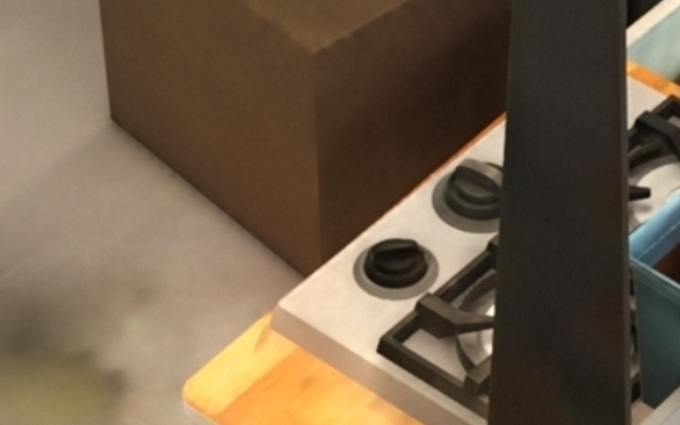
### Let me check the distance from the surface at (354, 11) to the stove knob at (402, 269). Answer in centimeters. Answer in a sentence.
As the crow flies, the surface at (354, 11) to the stove knob at (402, 269) is 71 cm.

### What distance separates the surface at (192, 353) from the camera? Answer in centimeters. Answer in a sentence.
The distance from the camera to the surface at (192, 353) is 262 cm.

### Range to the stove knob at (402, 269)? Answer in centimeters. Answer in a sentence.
The estimated depth of the stove knob at (402, 269) from the camera is 184 cm.

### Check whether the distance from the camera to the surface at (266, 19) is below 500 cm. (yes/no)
yes

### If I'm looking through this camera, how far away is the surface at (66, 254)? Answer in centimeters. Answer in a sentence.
From the lens, the surface at (66, 254) is about 271 cm away.

